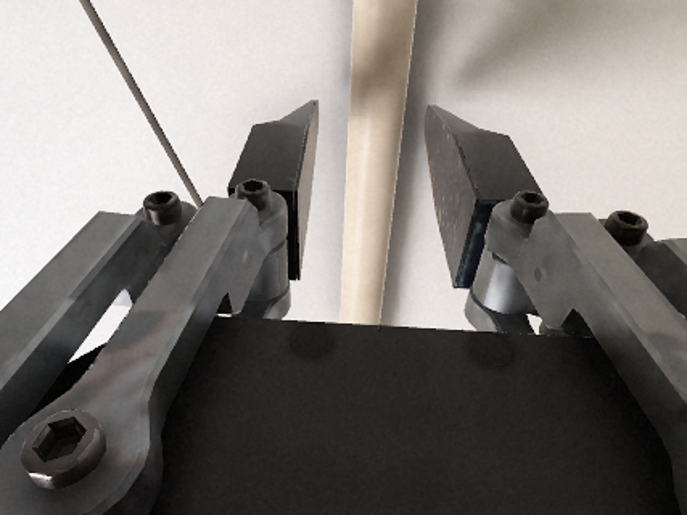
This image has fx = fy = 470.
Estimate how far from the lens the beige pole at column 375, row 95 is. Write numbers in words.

One hundred twenty-three millimetres.

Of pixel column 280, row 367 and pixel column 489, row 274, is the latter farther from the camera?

Yes.

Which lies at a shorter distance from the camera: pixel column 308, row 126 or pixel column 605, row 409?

Pixel column 605, row 409.

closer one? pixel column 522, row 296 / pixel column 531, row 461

Pixel column 531, row 461.

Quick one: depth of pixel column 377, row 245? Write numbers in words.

One hundred fifty-three millimetres.

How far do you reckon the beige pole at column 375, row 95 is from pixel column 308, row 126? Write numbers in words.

Thirty-two millimetres.

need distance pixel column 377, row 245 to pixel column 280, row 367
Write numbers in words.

One hundred nine millimetres.

